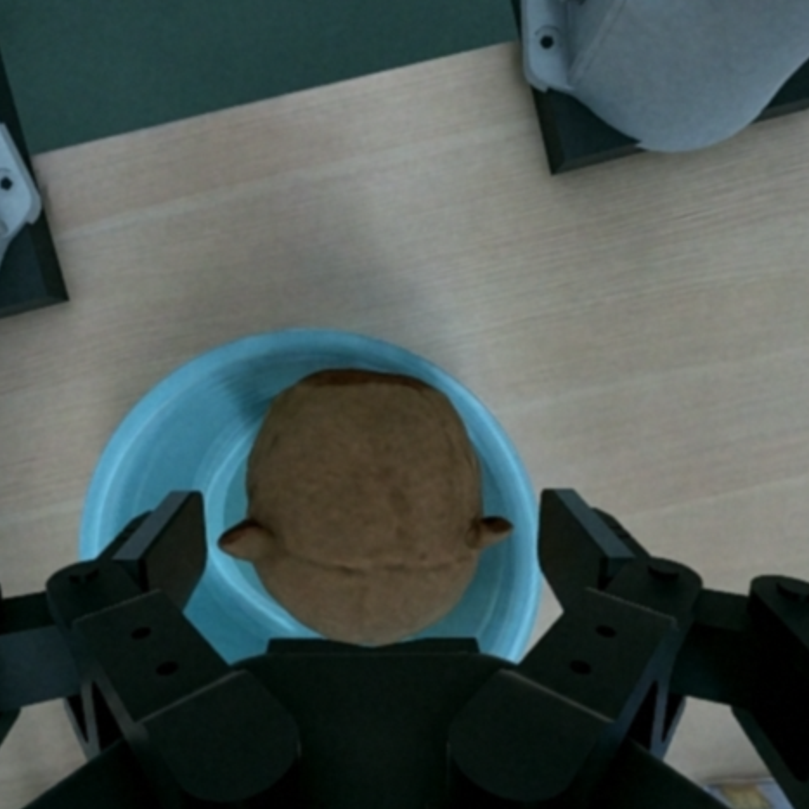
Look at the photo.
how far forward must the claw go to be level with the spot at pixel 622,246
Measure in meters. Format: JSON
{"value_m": 0.252}
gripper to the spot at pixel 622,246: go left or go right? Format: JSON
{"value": "right"}
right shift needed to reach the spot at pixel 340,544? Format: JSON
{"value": false}
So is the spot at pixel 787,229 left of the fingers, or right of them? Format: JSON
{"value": "right"}
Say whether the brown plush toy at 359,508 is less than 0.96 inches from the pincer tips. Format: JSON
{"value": false}
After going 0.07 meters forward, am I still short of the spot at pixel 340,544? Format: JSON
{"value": false}
